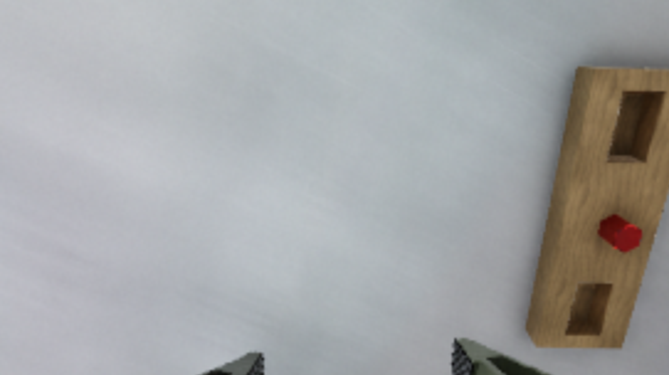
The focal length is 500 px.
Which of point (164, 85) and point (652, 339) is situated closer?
point (164, 85)

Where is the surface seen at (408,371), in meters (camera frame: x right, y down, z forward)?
(0.062, 0.151, 0.378)

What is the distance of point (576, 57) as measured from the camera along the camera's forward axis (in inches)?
12.39

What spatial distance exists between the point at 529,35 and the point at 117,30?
0.25 metres

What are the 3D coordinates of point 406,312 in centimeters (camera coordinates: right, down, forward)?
(5.7, 9.8, 36.4)

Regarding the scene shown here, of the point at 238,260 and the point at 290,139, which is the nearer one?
the point at 290,139

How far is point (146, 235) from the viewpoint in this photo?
0.36 m

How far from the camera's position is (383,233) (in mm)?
349

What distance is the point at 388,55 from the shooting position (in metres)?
0.32

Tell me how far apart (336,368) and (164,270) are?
6.01 inches

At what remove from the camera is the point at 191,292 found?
1.204ft

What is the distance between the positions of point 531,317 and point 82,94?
34.1 centimetres

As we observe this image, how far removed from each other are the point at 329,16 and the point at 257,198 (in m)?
0.12

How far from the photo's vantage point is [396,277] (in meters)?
0.36

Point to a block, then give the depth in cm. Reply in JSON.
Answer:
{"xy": [635, 149], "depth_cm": 31.4}

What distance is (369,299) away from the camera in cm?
36.3

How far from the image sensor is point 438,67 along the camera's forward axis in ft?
1.05

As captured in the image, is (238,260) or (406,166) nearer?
(406,166)
